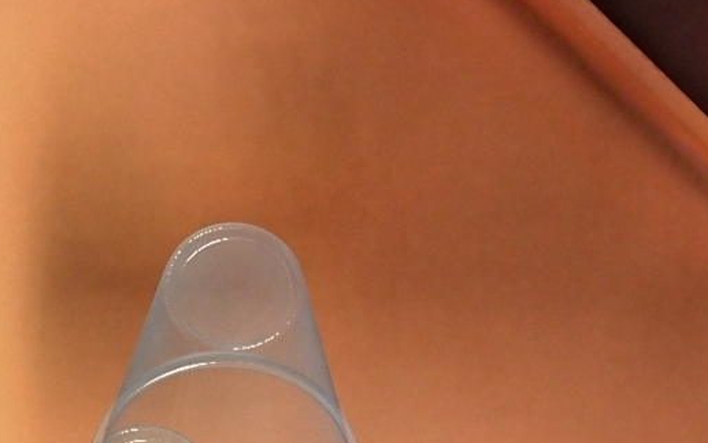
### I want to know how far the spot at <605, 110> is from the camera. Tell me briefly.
6.3 inches, roughly.

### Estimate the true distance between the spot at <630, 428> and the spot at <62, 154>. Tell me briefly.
I get 4.3 inches.

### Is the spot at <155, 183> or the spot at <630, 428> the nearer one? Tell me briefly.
The spot at <155, 183>, it seems.

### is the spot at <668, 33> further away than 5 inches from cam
yes

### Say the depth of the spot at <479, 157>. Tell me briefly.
It's about 6.4 inches away.

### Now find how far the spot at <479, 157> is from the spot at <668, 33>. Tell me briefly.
Roughly 1.3 inches in a straight line.

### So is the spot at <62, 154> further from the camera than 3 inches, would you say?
yes

